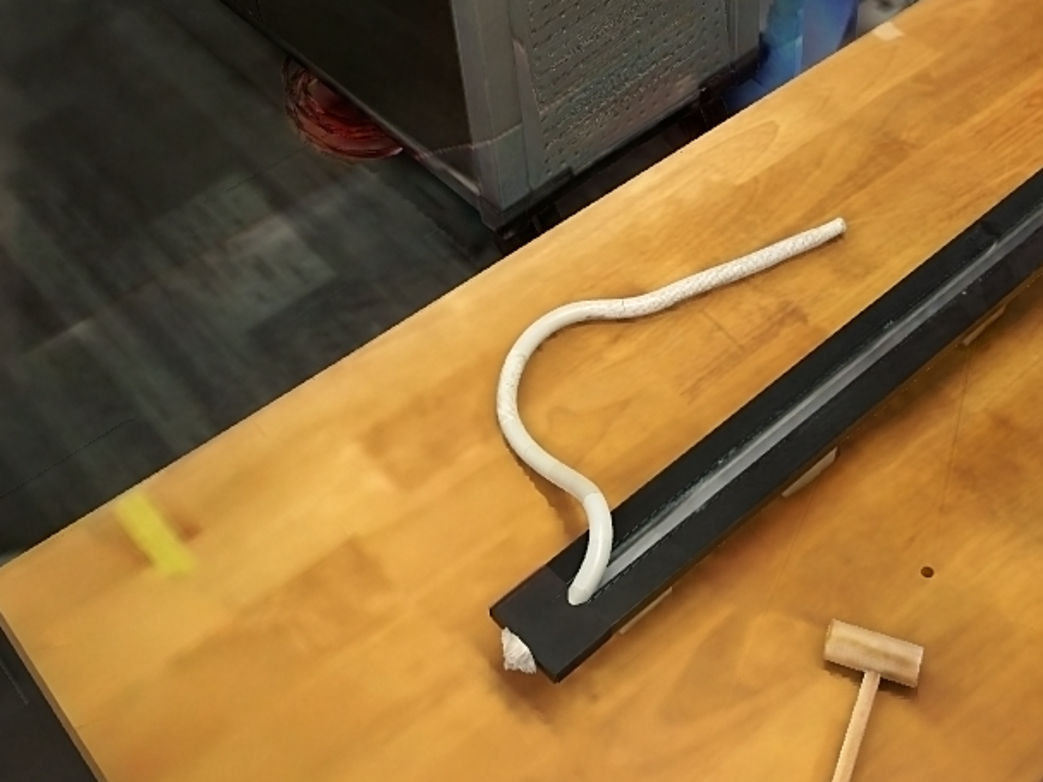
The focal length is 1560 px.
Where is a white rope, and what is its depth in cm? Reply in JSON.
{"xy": [573, 313], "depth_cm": 128.0}
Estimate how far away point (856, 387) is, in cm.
116.0
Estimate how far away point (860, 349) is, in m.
1.183
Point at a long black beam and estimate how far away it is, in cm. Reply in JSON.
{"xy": [939, 291], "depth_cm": 122.5}
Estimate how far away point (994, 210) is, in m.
1.279
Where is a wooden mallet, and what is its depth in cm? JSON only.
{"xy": [896, 659], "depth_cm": 103.3}
